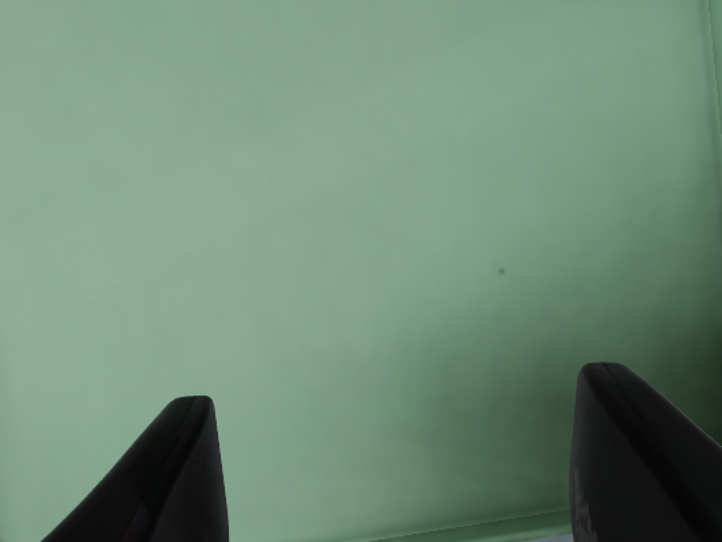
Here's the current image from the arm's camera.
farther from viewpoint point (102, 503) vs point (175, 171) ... point (175, 171)
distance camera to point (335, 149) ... 0.32 m
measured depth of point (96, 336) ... 0.31 m
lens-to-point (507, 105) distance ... 0.32 m
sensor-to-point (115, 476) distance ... 0.10 m
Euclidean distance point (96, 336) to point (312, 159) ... 0.09 m
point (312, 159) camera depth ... 0.32 m
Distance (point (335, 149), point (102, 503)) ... 0.23 m
